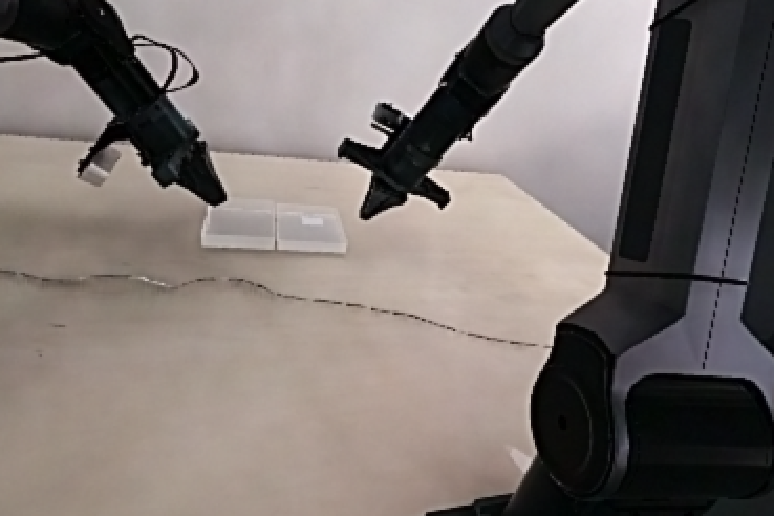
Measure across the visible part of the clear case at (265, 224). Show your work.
Real size ≈ 19.3 cm
Opposite edges: (203, 221), (343, 228)
Size in pixels = sqrt((343 - 203)^2 + (228 - 221)^2) = 140 px
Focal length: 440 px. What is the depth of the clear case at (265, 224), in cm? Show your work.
Depth = focal length * real size / size in pixels = 440 * 19.3 / 140 = 60.7 cm
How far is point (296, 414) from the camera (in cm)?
36.5
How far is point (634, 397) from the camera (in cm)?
19.2
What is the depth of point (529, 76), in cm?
93.3
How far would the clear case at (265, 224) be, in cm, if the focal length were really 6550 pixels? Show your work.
Depth = focal length * real size / size in pixels = 6550 * 19.3 / 140 = 903.0 cm
